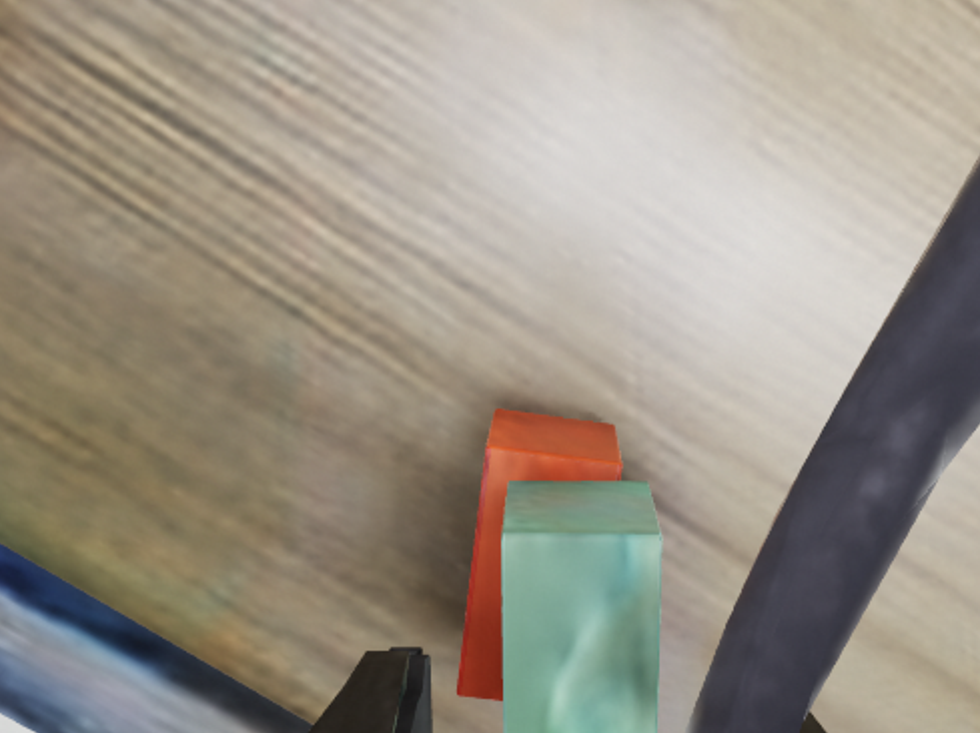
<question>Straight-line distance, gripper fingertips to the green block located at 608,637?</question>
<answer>1.6 cm</answer>
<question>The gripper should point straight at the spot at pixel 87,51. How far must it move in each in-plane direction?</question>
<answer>left by 10.9 cm, up by 12.1 cm</answer>
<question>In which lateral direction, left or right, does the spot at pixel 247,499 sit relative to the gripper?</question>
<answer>left</answer>
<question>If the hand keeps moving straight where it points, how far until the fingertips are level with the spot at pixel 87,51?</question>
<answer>6.9 cm</answer>
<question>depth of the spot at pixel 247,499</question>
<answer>24.7 cm</answer>
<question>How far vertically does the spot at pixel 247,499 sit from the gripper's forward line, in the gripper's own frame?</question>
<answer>up by 1.4 cm</answer>
